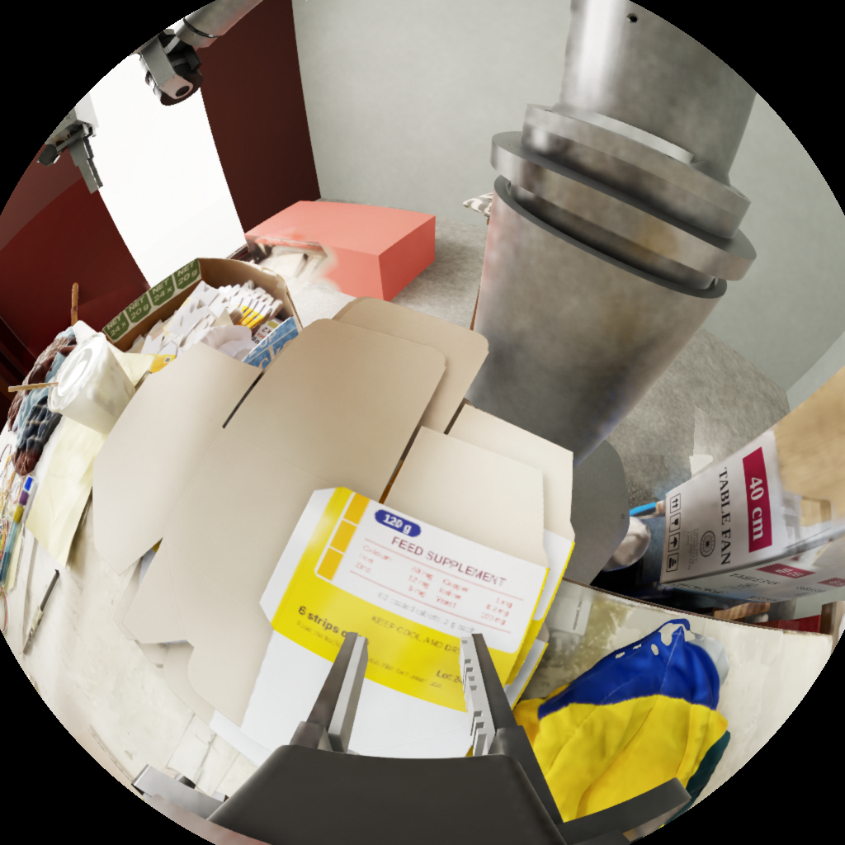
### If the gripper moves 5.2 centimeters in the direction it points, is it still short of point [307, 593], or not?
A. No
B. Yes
A

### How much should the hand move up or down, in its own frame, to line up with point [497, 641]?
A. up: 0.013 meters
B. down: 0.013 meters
B

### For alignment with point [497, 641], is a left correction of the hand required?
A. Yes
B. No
B

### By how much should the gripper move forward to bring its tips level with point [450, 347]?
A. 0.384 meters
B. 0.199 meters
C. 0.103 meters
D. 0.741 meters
C

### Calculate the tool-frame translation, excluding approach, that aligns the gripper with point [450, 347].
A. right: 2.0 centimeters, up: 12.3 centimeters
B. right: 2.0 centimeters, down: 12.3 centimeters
A

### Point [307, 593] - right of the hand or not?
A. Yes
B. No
B

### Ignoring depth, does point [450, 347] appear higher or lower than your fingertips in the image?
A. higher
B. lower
A

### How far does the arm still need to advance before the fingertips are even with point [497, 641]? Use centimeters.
1.9 centimeters.

